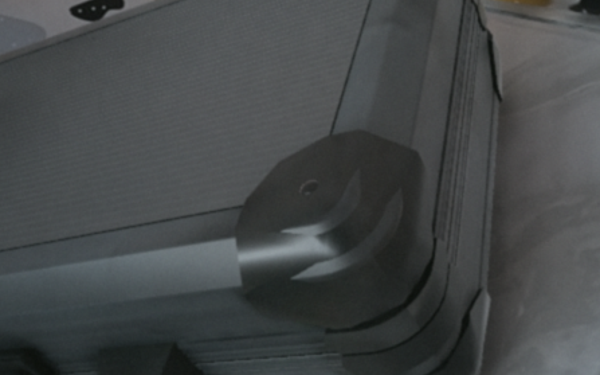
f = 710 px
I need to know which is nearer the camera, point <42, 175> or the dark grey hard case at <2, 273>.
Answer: The dark grey hard case at <2, 273>.
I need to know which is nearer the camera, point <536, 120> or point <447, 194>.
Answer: Point <447, 194>.
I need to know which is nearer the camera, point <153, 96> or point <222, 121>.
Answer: Point <222, 121>.
